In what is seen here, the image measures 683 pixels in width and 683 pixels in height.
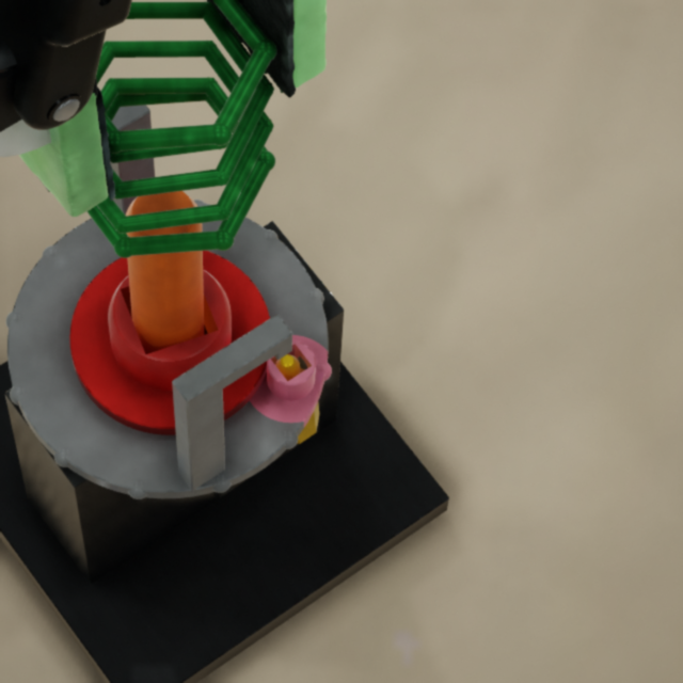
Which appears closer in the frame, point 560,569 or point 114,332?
point 114,332

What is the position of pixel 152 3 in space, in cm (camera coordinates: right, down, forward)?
(-3.1, -5.6, 45.4)

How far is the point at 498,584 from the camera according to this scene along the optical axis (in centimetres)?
60.3

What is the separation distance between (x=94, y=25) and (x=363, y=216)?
263mm

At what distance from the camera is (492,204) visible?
641 mm

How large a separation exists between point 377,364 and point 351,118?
64 mm

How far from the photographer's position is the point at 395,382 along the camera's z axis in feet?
2.039

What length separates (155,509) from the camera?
22.79 inches

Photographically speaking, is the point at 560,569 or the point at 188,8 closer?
the point at 188,8

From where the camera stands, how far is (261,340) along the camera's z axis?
1.635ft

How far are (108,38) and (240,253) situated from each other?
120 millimetres

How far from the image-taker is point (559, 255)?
2.086 feet

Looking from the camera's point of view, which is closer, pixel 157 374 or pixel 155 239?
pixel 155 239

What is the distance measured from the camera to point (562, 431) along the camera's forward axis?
0.618 metres

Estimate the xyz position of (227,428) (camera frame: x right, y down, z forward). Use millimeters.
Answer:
(-22, 17, 540)

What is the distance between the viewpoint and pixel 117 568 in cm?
59.3

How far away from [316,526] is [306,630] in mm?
23

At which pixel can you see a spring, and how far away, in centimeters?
(255, 161), 46.3 centimeters
